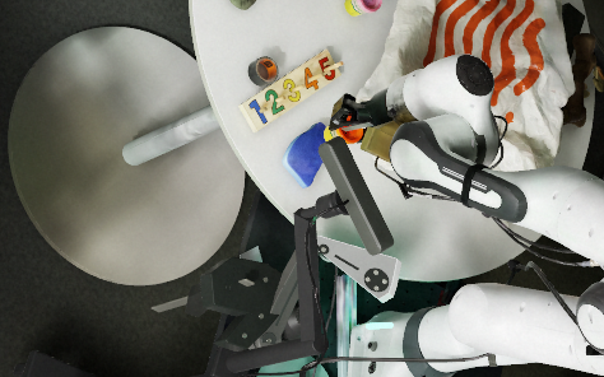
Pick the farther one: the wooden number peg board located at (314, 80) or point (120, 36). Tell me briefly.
It's point (120, 36).
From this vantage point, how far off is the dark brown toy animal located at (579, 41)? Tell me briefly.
3.38m or so.
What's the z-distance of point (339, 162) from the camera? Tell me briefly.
Approximately 2.46m.
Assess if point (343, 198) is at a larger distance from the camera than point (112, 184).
no
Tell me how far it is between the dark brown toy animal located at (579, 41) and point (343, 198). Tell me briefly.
They're about 1.06m apart.
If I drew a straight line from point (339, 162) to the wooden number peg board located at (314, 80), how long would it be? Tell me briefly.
They're about 0.61m apart.
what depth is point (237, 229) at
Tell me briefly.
Close to 4.20m.
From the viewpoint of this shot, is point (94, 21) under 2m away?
no
